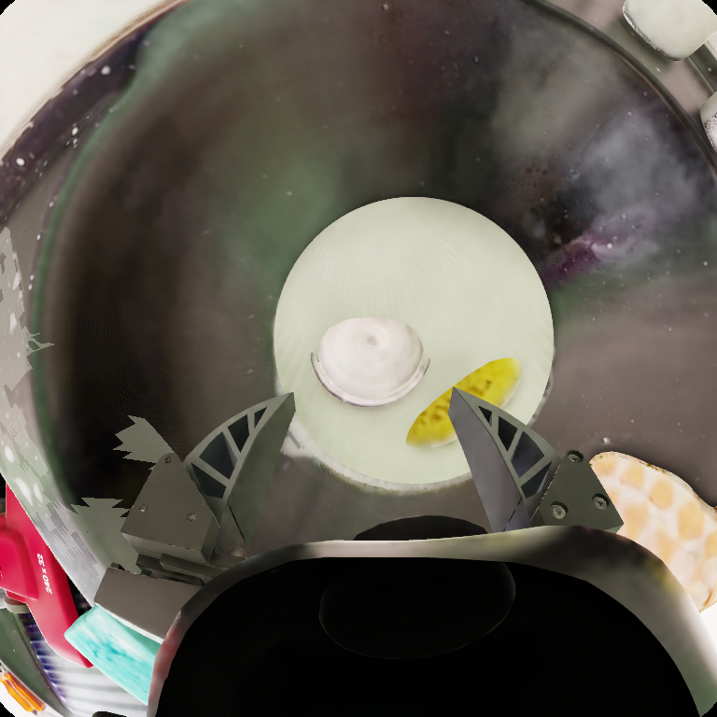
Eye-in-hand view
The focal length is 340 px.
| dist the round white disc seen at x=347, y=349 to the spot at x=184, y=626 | 26.7 cm |
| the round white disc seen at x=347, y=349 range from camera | 27.7 cm |
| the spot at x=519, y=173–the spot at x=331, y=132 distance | 15.9 cm |
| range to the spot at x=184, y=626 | 1.1 cm |
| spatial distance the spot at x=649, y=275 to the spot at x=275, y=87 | 32.0 cm |
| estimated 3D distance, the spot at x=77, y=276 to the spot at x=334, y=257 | 19.7 cm |
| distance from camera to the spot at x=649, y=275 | 20.6 cm |
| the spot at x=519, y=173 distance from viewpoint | 23.9 cm |
